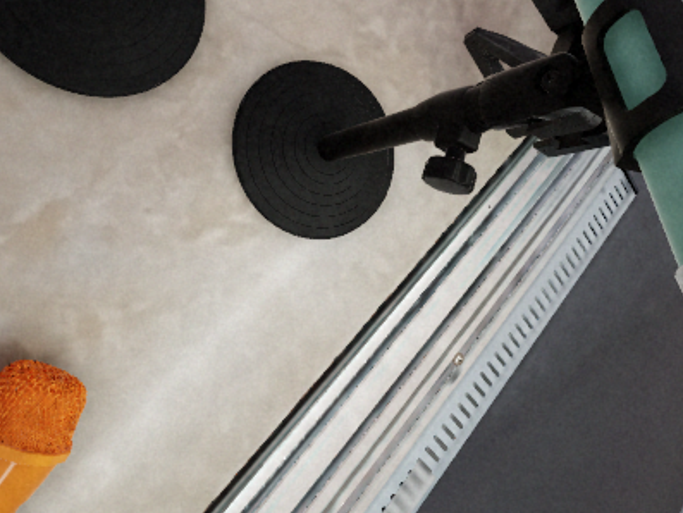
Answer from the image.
Q1. How much further away from here is the spot at (523, 441) than the spot at (351, 98)?
a: 4.3 inches
b: 2.0 inches
c: 0.9 inches
A1. a

Q2. How much distance separates the camera from the black stand near (288, 143)?
a: 12.9 inches
b: 19.5 inches
c: 8.5 inches
d: 5.6 inches
A2. a

Q3. Give the depth of the spot at (663, 40) relative to the camera.
a: 5.5 inches
b: 2.7 inches
A3. a

Q4. Of the spot at (449, 296) and the spot at (630, 52), which has the smaller depth?
a: the spot at (630, 52)
b: the spot at (449, 296)
A4. a

Q5. Find the depth of the spot at (603, 222).
a: 5.4 inches
b: 19.8 inches
c: 10.3 inches
A5. b

